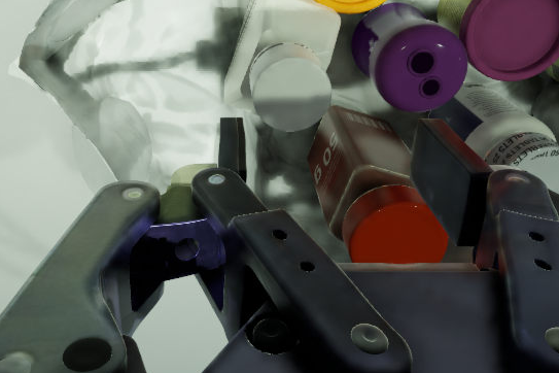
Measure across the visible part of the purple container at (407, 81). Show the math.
Actual size ≈ 4.2 cm
Edge pixels: (375, 89), (440, 24)
Size in the image = √((440 − 375)² + (89 − 24)²) = 92 px
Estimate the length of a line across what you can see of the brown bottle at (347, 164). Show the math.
Actual size ≈ 5.8 cm
Edge pixels: (316, 188), (395, 130)
Size in the image = √((395 − 316)² + (188 − 130)²) = 98 px
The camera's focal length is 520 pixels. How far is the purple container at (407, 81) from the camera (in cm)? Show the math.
Distance from the camera = focal length × actual size / size in the image = 520 × 4.2 / 92 = 23.7 cm
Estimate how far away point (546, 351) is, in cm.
6.9
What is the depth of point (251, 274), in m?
0.097
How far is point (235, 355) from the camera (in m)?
0.077
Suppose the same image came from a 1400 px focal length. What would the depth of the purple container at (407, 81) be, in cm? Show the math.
Distance from the camera = focal length × actual size / size in the image = 1400 × 4.2 / 92 = 63.9 cm
